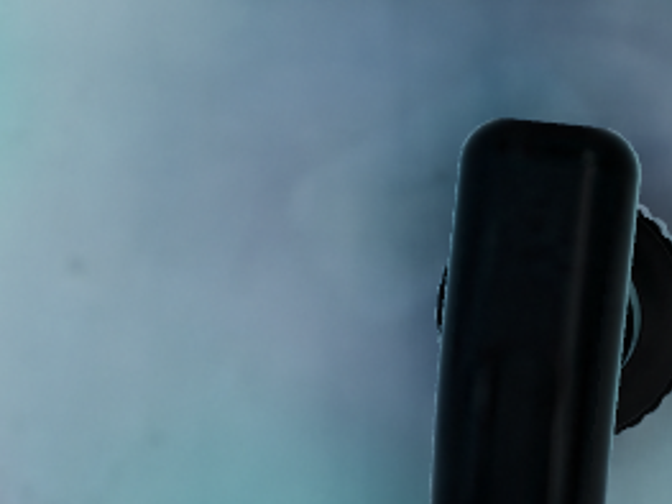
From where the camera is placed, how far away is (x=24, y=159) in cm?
22.2

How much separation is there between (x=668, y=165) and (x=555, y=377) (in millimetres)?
57

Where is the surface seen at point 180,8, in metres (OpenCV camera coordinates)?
(-0.020, -0.031, 0.218)

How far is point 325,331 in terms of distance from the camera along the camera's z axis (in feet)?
0.695

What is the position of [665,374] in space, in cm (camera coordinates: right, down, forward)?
(3.6, 1.3, 18.6)

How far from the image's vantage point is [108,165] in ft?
0.720

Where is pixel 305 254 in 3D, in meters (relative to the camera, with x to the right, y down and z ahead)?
(-0.004, 0.000, 0.213)

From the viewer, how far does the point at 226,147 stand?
21.6cm

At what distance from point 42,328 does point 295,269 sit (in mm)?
33

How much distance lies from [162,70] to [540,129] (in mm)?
76

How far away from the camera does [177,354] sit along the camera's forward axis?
216 mm

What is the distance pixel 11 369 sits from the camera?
221mm

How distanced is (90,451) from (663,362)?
0.244 feet

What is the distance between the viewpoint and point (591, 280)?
0.154 m

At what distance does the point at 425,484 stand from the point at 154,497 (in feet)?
0.111

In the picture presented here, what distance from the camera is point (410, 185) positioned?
0.210 metres

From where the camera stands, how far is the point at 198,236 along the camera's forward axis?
8.51 inches

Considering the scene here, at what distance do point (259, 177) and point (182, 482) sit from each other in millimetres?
39
